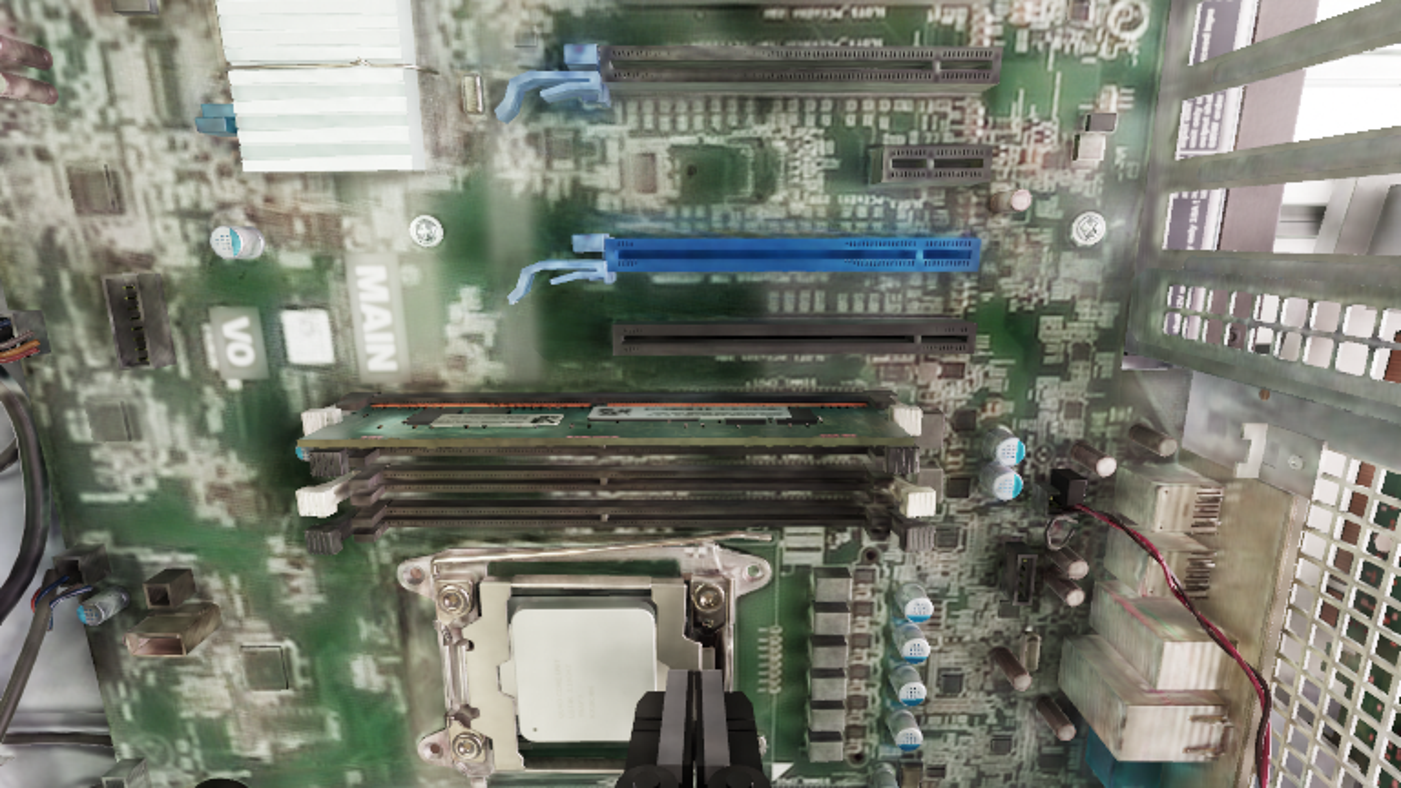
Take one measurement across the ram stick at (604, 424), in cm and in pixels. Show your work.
True span ≈ 13.3 cm
Edge pixels: (325, 426), (899, 423)
Span in the image = sqrt((899 - 325)^2 + (426 - 423)^2) = 574 px
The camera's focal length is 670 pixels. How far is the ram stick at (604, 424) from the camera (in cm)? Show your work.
Depth = focal length * true span / span in the image = 670 * 13.3 / 574 = 15.5 cm
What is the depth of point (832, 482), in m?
0.178
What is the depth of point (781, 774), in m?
0.203
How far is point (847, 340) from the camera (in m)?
0.168
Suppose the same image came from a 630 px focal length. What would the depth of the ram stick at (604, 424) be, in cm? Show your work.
Depth = focal length * true span / span in the image = 630 * 13.3 / 574 = 14.6 cm
